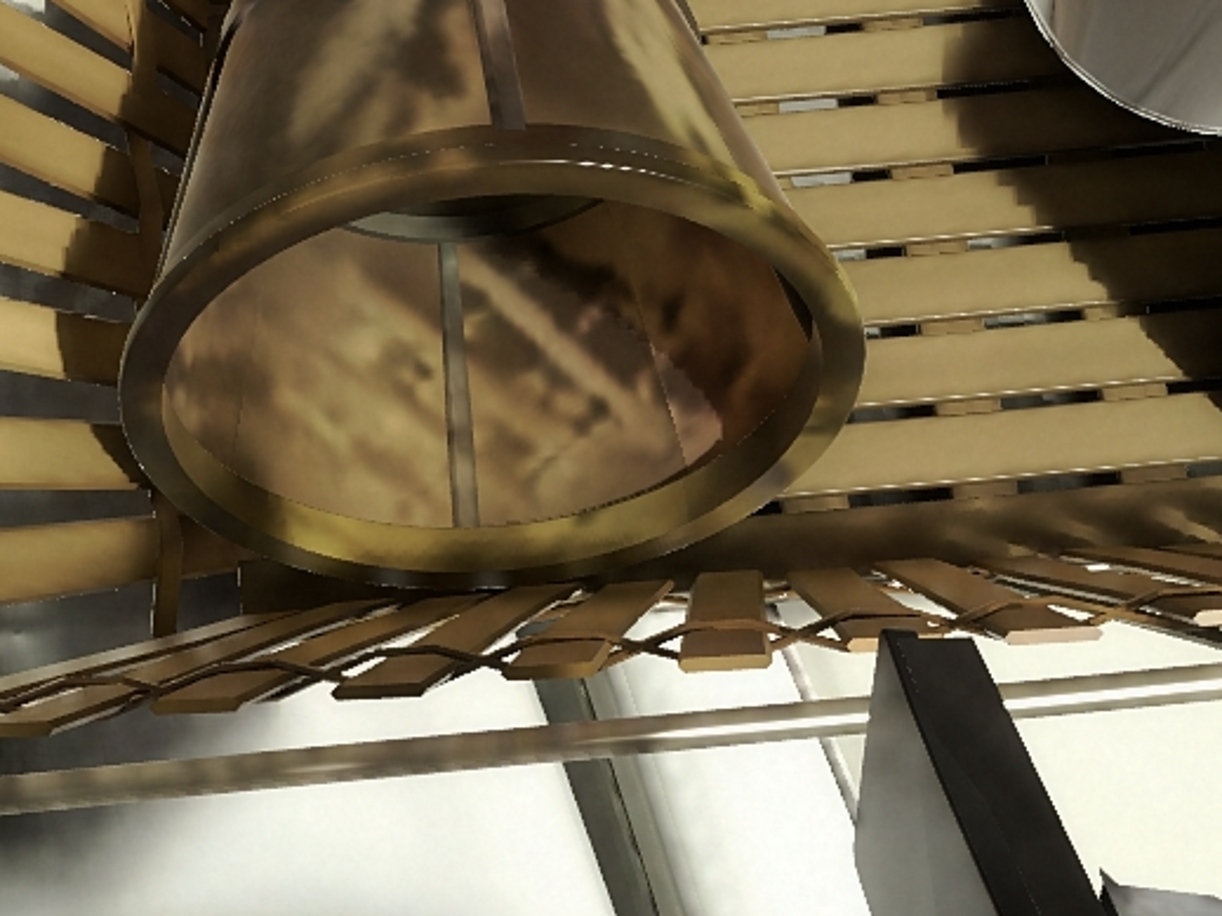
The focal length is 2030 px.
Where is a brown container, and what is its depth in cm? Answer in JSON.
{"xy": [441, 158], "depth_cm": 21.7}
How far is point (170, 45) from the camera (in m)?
0.318
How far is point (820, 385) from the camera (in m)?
0.249
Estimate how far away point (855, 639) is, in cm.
20.9
